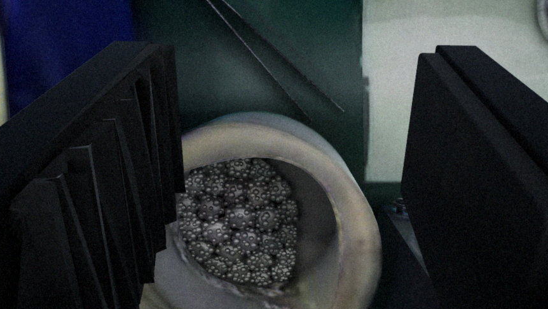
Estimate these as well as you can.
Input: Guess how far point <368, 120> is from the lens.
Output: 231 millimetres
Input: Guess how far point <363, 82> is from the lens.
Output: 228 millimetres
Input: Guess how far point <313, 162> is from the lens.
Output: 178 millimetres
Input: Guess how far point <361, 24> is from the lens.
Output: 223 millimetres
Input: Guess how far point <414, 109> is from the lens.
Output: 80 millimetres
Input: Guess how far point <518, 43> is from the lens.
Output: 222 millimetres
